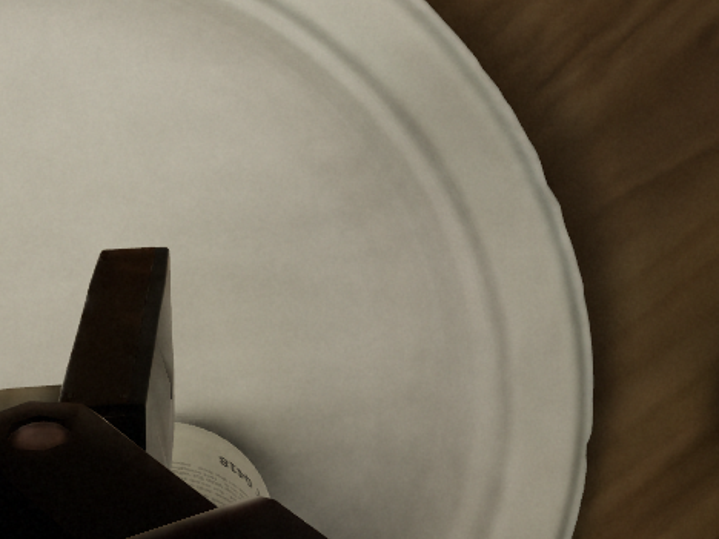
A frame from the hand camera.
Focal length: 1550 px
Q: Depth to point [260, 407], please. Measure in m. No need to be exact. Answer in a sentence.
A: Measured from the camera, point [260, 407] is 0.31 m away.
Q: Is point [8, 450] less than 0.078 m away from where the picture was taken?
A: No
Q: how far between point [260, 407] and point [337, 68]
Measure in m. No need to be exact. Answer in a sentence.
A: Point [260, 407] and point [337, 68] sit about 0.07 m from each other.
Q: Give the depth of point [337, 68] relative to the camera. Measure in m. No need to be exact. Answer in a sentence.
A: Point [337, 68] appears at a camera distance of 0.28 m.
